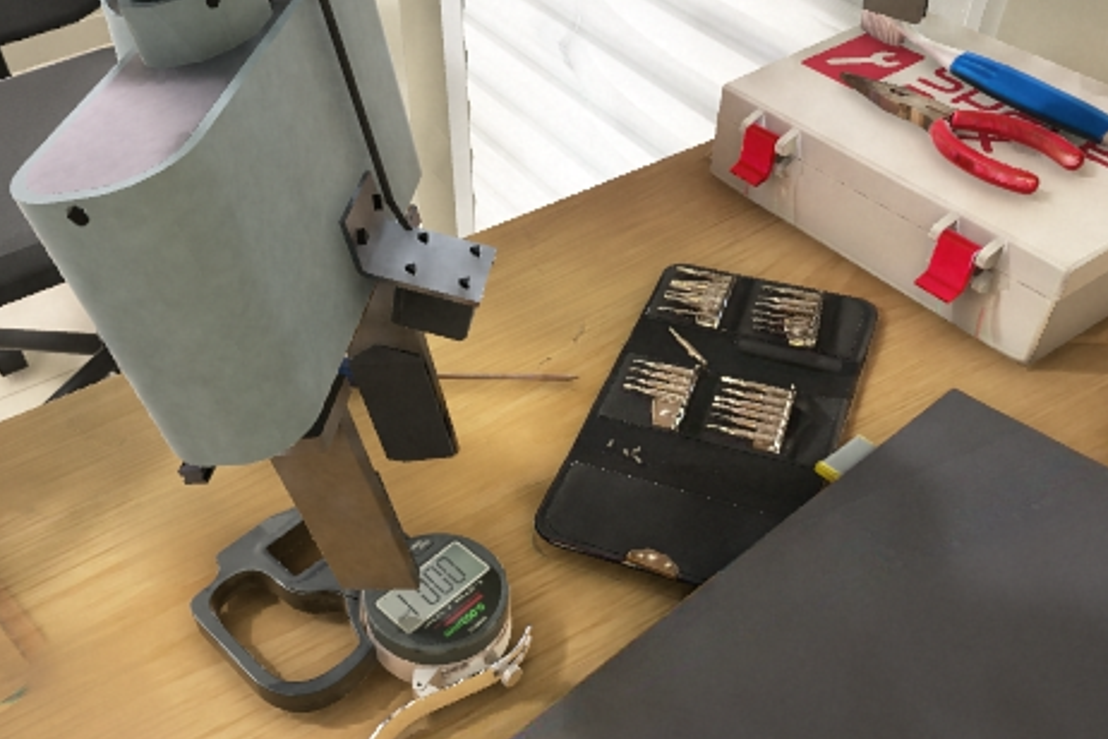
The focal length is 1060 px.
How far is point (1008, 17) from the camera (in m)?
0.667
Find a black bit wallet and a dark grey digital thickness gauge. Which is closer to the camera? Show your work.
Black bit wallet: pixel (754, 406), depth: about 47.6 cm
Dark grey digital thickness gauge: pixel (437, 637), depth: about 38.6 cm
Compare the depths: 38.6 < 47.6
Closer: dark grey digital thickness gauge
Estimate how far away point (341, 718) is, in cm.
39.6
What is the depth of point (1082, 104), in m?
0.508
